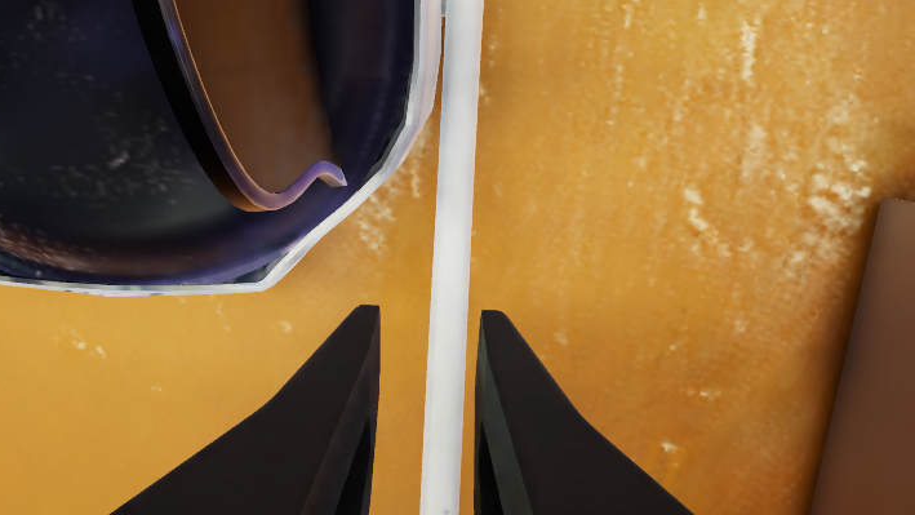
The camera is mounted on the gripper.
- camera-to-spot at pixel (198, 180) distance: 137 mm
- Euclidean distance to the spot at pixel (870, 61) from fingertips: 158 mm
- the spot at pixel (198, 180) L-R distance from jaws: left 38 mm
